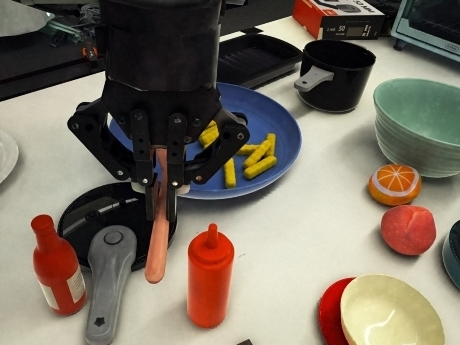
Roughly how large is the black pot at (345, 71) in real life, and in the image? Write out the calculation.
Actual size ≈ 10.7 cm
Edges: (300, 67), (366, 83)
Size in the image = sqrt((366 - 300)^2 + (83 - 67)^2) = 68 px
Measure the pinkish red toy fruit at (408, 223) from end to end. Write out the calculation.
Actual size ≈ 5.1 cm
Edges: (408, 205), (408, 254)
Size in the image = 254 - 205 = 49 px
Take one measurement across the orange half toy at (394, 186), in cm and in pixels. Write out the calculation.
Actual size ≈ 4.9 cm
Edges: (394, 164), (394, 205)
Size in the image = 205 - 164 = 41 px
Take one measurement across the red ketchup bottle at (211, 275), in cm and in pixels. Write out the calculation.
Actual size ≈ 3.4 cm
Edges: (187, 275), (231, 276)
Size in the image = sqrt((231 - 187)^2 + (276 - 275)^2) = 44 px
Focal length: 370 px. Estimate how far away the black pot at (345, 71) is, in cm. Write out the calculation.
Distance from the camera = focal length * actual size / size in the image = 370 * 10.7 / 68 = 58.2 cm
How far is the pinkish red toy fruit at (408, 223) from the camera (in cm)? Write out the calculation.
Distance from the camera = focal length * actual size / size in the image = 370 * 5.1 / 49 = 38.5 cm
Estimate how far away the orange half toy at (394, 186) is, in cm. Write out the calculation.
Distance from the camera = focal length * actual size / size in the image = 370 * 4.9 / 41 = 44.2 cm
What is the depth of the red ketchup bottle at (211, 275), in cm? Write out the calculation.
Distance from the camera = focal length * actual size / size in the image = 370 * 3.4 / 44 = 28.6 cm
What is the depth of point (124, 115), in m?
0.258
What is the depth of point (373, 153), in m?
0.537
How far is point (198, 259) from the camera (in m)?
0.268
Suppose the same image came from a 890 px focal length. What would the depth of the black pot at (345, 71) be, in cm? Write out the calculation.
Distance from the camera = focal length * actual size / size in the image = 890 * 10.7 / 68 = 140.0 cm
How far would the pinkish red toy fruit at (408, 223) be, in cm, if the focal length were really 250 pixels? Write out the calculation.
Distance from the camera = focal length * actual size / size in the image = 250 * 5.1 / 49 = 26.0 cm
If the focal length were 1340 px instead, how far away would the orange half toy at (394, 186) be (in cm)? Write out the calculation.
Distance from the camera = focal length * actual size / size in the image = 1340 * 4.9 / 41 = 160.1 cm
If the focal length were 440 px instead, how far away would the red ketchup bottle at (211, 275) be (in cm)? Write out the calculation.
Distance from the camera = focal length * actual size / size in the image = 440 * 3.4 / 44 = 34.0 cm
